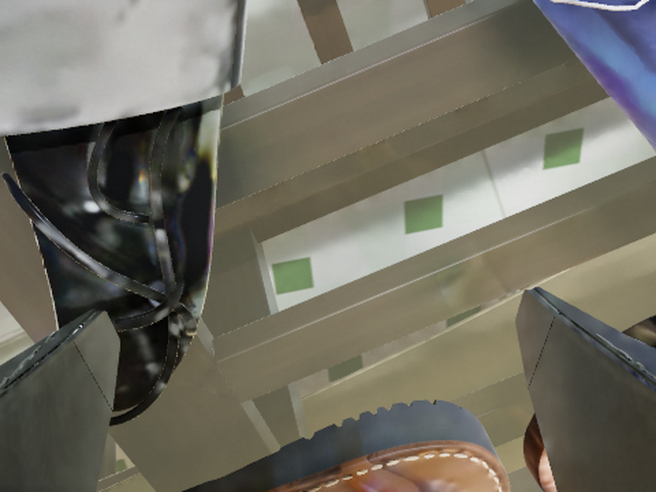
**Question:** Relative to my gripper, is point (390,416) on the left or the right?
**Answer:** right

**Question:** Along the gripper's pointing direction, how far is the fingertip plane from point (380,469) in cm? No need to be exact. Digits only.
**Answer:** 3

**Question:** Tell me how far into the scene point (390,416) sits, measured from the camera. (Unit: cm) No need to be exact. Digits only.
**Answer:** 30

**Question:** Should the jaws be shifted right to match up with point (380,469)?
**Answer:** Yes.

